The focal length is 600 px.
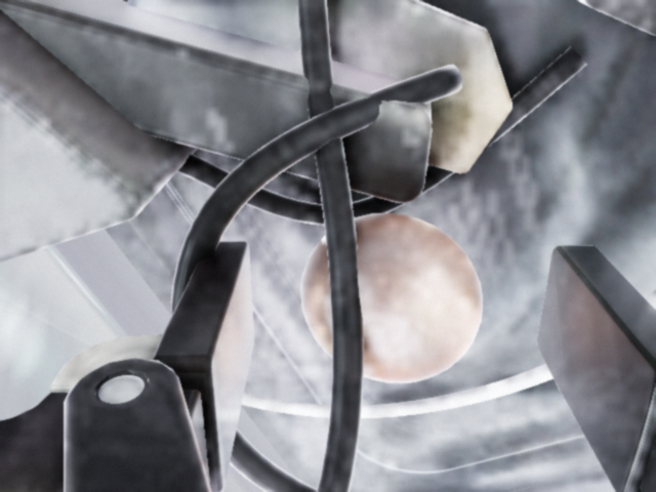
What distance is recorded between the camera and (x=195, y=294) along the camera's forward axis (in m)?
0.086

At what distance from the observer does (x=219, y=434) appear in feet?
0.252

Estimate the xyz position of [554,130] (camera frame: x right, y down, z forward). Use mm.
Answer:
(47, -24, 126)

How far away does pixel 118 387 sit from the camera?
0.062 m

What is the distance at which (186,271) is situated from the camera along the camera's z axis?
96mm

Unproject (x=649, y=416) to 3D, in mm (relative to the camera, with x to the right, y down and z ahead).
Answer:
(39, 21, 73)

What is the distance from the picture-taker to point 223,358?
0.263ft

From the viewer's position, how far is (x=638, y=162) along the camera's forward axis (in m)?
0.127

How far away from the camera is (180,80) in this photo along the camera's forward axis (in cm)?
10.6

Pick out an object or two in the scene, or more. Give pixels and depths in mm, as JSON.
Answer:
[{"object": "ball", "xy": [413, 277], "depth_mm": 98}]

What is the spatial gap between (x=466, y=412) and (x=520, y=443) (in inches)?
0.72

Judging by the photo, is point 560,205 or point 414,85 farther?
point 560,205

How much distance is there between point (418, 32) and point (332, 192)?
0.125 ft

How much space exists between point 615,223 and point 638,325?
6.2 centimetres

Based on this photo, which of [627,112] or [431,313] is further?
[627,112]

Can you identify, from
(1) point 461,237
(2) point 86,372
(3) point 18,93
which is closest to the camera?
(2) point 86,372

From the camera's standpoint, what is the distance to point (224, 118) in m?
0.109

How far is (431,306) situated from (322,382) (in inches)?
3.07
